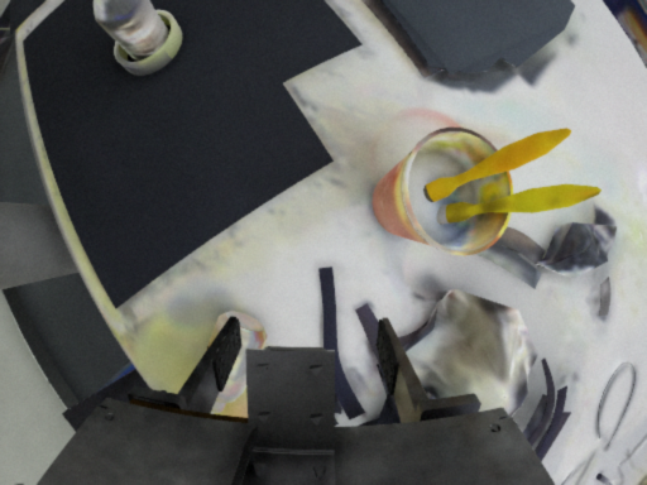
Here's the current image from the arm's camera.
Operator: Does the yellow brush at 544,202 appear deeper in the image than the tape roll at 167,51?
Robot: No.
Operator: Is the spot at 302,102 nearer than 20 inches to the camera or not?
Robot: Yes.
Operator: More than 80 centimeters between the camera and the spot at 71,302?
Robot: Yes.
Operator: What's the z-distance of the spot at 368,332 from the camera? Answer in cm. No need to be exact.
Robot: About 39 centimeters.
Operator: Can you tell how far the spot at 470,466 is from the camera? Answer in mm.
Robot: About 72 millimeters.
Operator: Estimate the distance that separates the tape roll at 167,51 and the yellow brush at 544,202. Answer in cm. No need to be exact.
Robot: About 47 centimeters.
